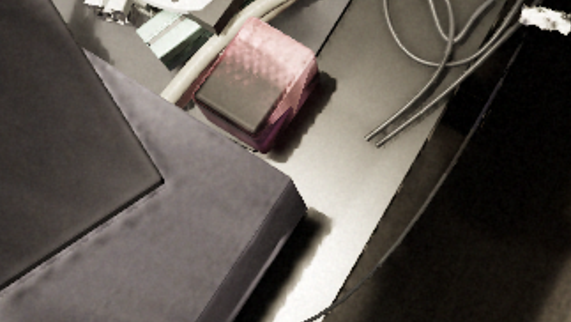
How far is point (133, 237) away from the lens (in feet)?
2.46

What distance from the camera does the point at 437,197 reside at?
67.16 inches

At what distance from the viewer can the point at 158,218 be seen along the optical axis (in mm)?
751

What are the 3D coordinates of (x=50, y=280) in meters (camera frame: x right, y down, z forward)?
(-0.180, 0.091, 0.750)

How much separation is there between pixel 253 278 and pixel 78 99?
0.698 feet

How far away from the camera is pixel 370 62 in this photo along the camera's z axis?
887 millimetres

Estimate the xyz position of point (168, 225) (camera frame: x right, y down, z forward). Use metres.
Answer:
(-0.090, 0.050, 0.748)

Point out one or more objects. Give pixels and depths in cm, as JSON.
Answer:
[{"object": "pink box", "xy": [251, 66], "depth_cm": 81.9}, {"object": "grey cable coil", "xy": [531, 16], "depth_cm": 84.5}]

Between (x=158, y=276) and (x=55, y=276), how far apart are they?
8.0cm

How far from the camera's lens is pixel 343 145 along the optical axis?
0.87 meters

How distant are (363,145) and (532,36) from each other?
1.00 meters

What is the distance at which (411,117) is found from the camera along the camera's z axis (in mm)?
859

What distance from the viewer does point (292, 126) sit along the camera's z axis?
882mm

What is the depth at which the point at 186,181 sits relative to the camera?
756 millimetres
